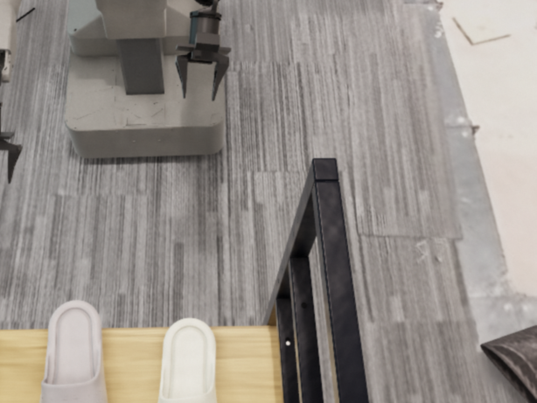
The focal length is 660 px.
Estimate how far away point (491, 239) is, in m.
2.099
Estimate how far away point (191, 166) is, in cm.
223.8
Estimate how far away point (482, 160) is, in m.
2.244
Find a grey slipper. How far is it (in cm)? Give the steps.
Location: (73, 329)
Edge pixels: (44, 370), (104, 370)
Size in the image = 104 - 44 = 60 px
Real size ~ 9.3 cm
Distance from the camera = focal length * real size / size in the image = 660 * 9.3 / 60 = 102.3 cm
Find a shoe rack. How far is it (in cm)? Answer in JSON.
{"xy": [271, 386], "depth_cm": 107.4}
